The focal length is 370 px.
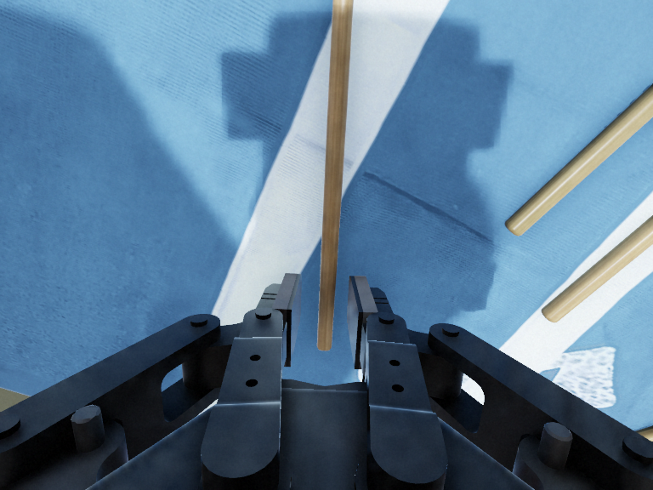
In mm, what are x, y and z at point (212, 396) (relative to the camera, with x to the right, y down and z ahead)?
(-34, 46, 110)

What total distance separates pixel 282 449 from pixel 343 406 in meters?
0.017

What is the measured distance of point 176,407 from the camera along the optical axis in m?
0.102

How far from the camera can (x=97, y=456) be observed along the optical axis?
72 millimetres

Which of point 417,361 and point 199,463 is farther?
point 417,361

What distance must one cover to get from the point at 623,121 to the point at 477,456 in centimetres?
12.4

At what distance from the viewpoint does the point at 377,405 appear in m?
0.071

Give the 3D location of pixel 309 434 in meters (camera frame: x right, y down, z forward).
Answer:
(-0.003, 0.037, 0.071)

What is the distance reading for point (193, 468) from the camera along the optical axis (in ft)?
0.206

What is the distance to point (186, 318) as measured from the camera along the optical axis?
111 mm

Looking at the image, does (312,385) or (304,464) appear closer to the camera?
(304,464)

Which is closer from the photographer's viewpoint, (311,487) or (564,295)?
(311,487)

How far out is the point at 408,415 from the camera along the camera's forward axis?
65 millimetres

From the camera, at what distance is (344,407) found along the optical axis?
7.8 cm

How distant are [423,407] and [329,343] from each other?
105mm

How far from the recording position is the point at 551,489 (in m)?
0.069

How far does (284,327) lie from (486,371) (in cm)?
6.0

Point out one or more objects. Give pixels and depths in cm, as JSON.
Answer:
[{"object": "brown wooden chopstick", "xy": [333, 196], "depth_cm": 13.8}]
